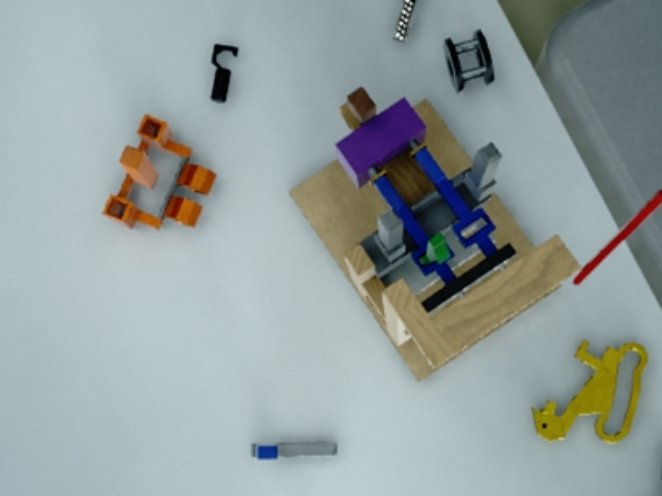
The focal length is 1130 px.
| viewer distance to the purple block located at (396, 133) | 693mm. |
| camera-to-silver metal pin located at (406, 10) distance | 853mm. |
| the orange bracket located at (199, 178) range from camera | 837mm. |
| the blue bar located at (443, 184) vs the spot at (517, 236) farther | The spot at (517, 236). |
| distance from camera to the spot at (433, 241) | 626mm. |
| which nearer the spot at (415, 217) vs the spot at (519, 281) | The spot at (519, 281). |
